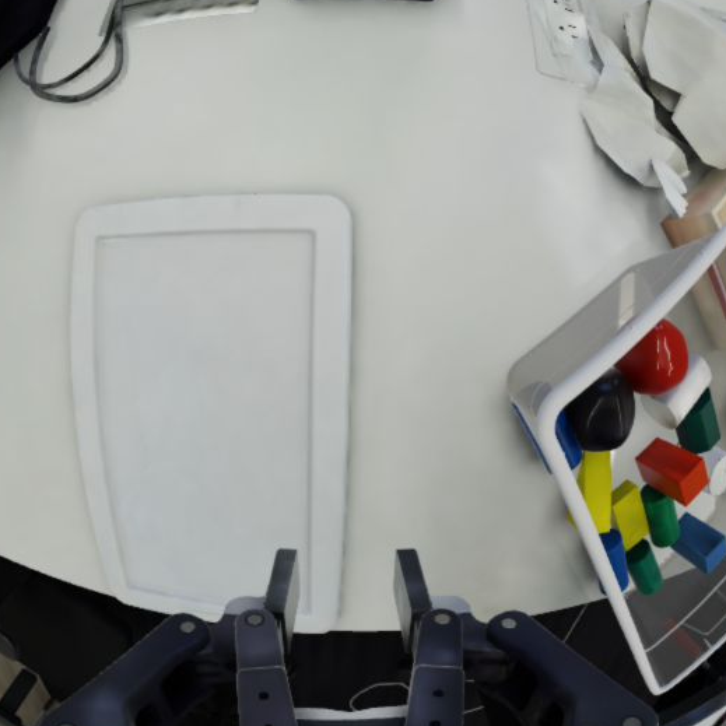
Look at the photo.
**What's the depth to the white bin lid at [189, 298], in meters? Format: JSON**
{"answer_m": 0.245}

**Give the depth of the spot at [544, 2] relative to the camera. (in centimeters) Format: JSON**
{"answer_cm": 22.7}

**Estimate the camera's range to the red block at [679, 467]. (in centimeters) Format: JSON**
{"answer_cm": 23.7}

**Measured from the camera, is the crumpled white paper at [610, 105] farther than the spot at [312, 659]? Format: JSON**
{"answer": false}

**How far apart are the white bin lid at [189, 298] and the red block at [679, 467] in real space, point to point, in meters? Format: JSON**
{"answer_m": 0.371}

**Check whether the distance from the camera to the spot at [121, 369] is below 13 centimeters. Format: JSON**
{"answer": false}

